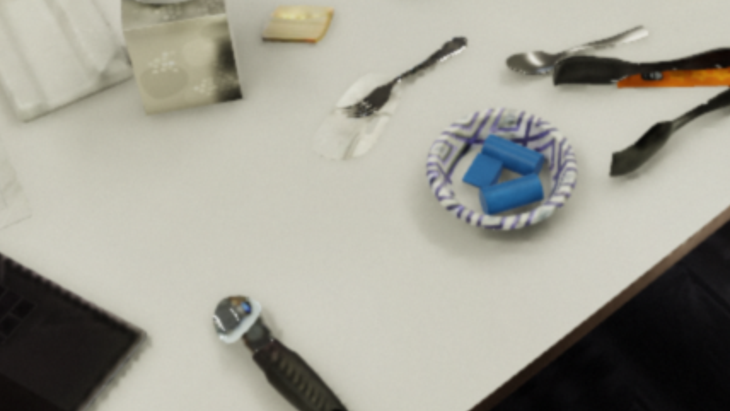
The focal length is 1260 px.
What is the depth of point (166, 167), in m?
1.317
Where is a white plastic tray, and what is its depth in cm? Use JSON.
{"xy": [34, 60], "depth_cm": 140.7}
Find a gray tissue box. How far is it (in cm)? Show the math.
Pixel: (174, 36)
Edges: (122, 33), (230, 15)
Apparent span = sqrt((230 - 122)^2 + (33 - 15)^2) = 109 px
True span ≈ 10.8 cm
Distance from the camera = focal length * true span / apparent span = 1260 * 10.8 / 109 = 124.8 cm
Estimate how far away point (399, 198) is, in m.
1.286
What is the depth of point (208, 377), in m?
1.143
